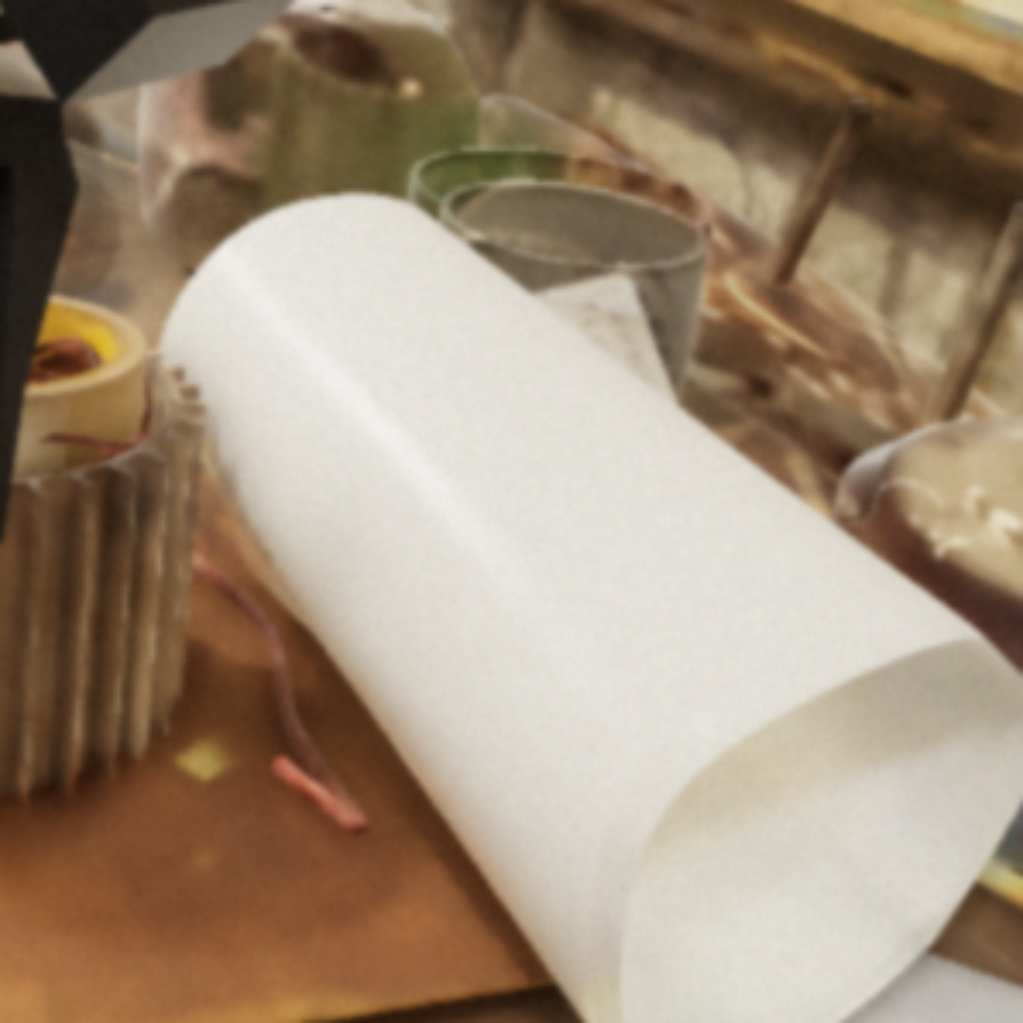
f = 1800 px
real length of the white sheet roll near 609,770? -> 27.6 centimetres
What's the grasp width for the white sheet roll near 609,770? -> 12.0 centimetres
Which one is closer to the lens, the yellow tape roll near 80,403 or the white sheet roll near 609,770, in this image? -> the white sheet roll
